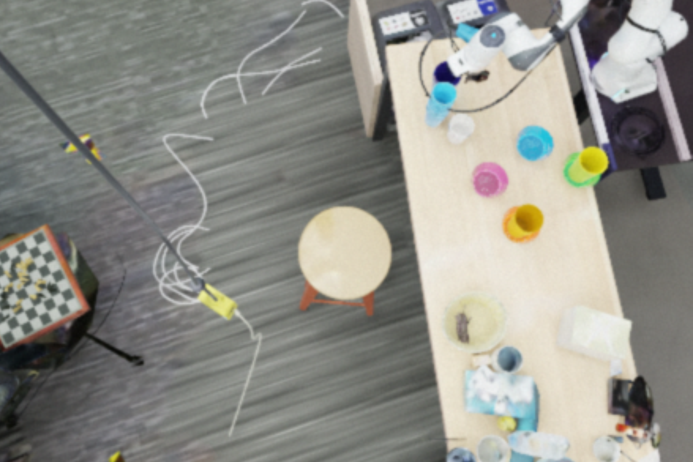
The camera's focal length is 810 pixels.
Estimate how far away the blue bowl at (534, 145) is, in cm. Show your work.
True span ≈ 11.8 cm
Edge pixels: (516, 143), (553, 143)
Span in the image = 553 - 516 = 37 px
Depth = focal length × true span / span in the image = 810 × 11.8 / 37 = 258.3 cm
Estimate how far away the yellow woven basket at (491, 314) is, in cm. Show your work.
True span ≈ 19.7 cm
Edge pixels: (442, 322), (508, 322)
Span in the image = 508 - 442 = 66 px
Depth = focal length × true span / span in the image = 810 × 19.7 / 66 = 241.8 cm
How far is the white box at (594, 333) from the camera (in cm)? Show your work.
True span ≈ 19.9 cm
Edge pixels: (560, 323), (628, 344)
Span in the image = √((628 - 560)² + (344 - 323)²) = 71 px
Depth = focal length × true span / span in the image = 810 × 19.9 / 71 = 227.0 cm
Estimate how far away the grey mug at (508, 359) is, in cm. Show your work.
True span ≈ 9.8 cm
Edge pixels: (490, 359), (522, 359)
Span in the image = 522 - 490 = 32 px
Depth = focal length × true span / span in the image = 810 × 9.8 / 32 = 248.1 cm
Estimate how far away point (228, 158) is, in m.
3.689
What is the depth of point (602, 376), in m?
2.450
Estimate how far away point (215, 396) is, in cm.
336.0
